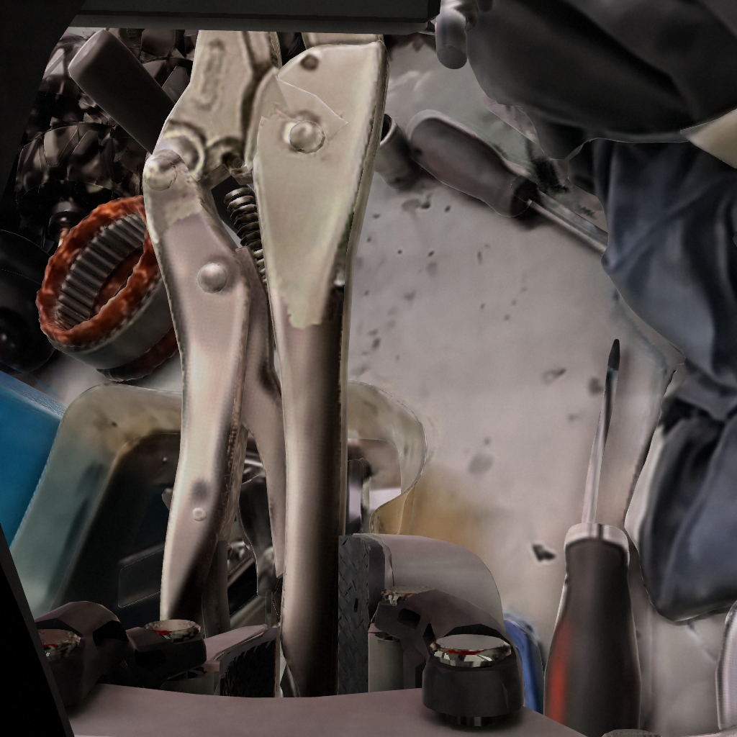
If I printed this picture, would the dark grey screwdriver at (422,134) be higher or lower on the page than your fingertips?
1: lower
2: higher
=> 2
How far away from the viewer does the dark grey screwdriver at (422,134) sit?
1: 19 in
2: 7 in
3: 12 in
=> 1
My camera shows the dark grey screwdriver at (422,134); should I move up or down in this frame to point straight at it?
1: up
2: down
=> 1
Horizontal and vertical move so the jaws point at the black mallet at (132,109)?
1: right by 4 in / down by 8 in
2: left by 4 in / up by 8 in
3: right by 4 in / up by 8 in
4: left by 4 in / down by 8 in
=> 2
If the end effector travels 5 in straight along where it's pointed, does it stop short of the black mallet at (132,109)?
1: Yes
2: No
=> 1
